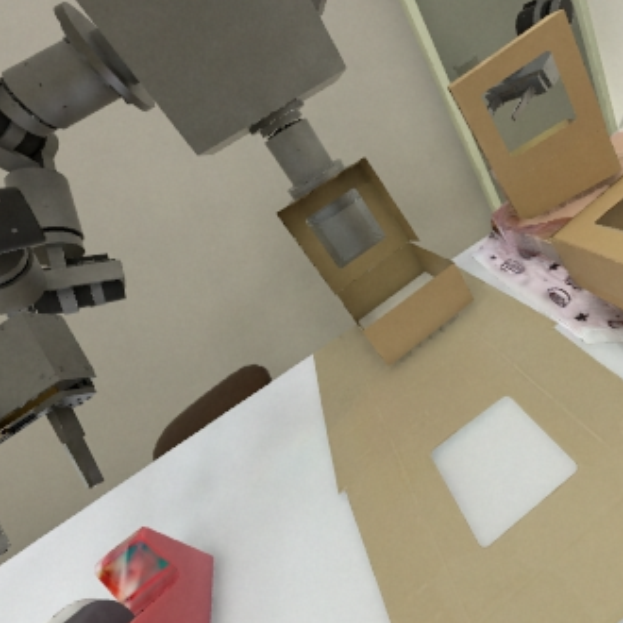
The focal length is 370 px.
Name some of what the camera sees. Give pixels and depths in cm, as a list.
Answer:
- open brown window box (355, 236): 60.3 cm
- flat brown box blank (471, 525): 28.9 cm

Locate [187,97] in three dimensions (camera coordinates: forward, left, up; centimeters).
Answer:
(66.1, 19.2, 37.2)

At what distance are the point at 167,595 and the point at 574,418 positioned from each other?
0.389m

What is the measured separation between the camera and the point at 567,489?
0.253 meters

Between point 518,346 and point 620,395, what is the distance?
0.118m

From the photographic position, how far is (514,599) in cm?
23.7

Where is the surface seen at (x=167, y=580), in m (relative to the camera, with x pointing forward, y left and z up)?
(0.424, 0.117, -0.244)

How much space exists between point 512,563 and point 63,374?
398mm

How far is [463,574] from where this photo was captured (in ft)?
0.887

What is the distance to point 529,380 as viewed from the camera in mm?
338

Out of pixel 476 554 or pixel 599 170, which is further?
pixel 599 170

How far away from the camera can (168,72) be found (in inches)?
25.43

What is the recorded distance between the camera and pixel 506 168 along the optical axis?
1.478 feet

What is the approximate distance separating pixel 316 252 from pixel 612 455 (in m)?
0.471

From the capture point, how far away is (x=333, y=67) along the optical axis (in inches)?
25.04

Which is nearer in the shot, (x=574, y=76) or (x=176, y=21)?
(x=574, y=76)

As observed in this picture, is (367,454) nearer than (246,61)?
Yes

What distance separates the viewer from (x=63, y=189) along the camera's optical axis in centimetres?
76.6
